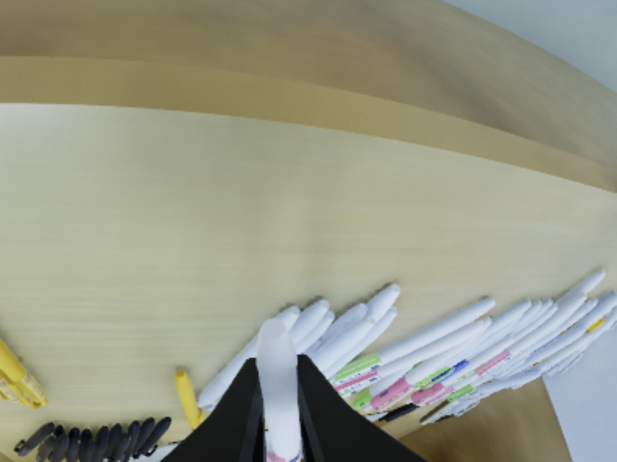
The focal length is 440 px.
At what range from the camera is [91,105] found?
0.099 metres

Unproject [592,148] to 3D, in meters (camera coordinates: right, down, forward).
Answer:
(0.462, -0.138, 0.602)

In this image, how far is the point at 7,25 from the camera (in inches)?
11.37

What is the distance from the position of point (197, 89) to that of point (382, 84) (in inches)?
13.22

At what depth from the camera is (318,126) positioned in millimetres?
126

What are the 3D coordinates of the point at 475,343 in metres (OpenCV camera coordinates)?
(0.132, 0.086, 0.317)

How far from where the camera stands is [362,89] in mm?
394

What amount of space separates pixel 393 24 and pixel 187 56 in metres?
0.370

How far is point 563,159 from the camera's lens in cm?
19.7

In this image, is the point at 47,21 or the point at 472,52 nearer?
the point at 47,21

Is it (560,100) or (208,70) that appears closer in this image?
(208,70)

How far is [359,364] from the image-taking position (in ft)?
0.965

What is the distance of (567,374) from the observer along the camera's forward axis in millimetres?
455

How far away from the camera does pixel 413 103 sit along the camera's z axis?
416mm

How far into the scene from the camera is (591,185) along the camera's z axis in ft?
0.634

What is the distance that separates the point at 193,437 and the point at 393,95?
1.302 ft

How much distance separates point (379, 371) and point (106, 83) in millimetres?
269

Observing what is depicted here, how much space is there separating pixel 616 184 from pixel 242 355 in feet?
0.798

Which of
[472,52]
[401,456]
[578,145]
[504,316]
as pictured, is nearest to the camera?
[401,456]

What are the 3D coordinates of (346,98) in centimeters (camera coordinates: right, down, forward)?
(1.3, -4.5, 14.4)

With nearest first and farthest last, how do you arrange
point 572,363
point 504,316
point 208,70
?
point 208,70 → point 504,316 → point 572,363

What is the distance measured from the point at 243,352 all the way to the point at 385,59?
1.228 ft

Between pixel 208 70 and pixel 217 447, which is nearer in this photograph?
pixel 217 447
